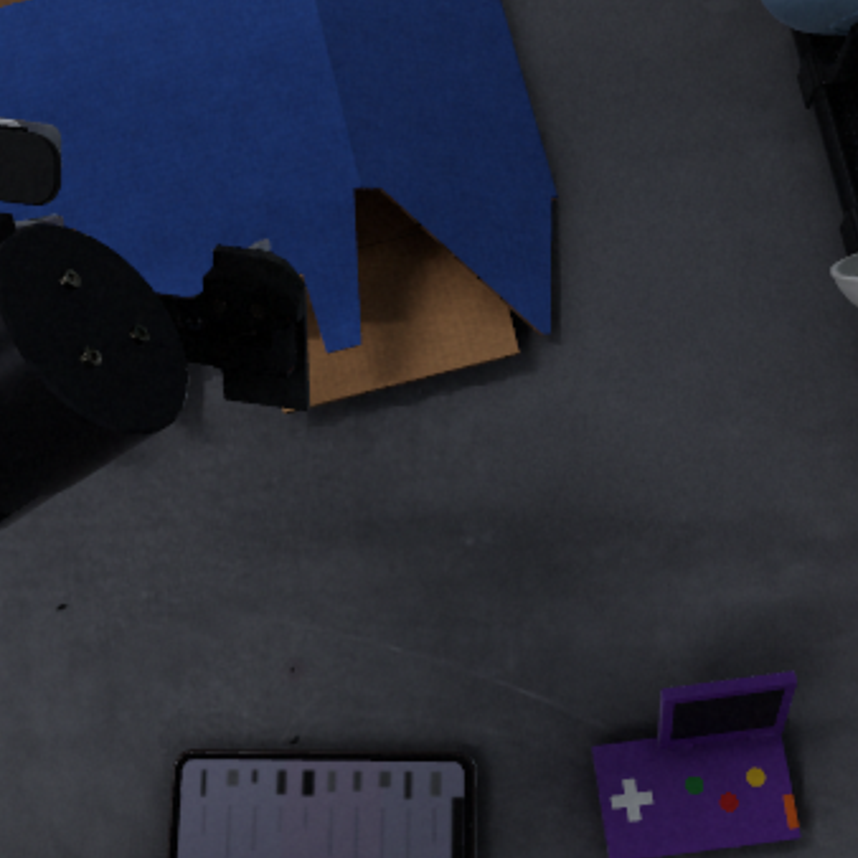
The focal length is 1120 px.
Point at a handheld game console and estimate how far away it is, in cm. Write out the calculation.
Location: (737, 734)
Edges: (597, 780), (783, 756)
Size in pixels = √((783 − 597)² + (780 − 756)²) = 188 px
Actual size ≈ 9.1 cm
Depth = focal length × actual size / size in pixels = 1120 × 9.1 / 188 = 54.2 cm
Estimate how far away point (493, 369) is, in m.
0.611
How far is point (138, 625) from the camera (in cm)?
59.5
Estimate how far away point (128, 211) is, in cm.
57.4
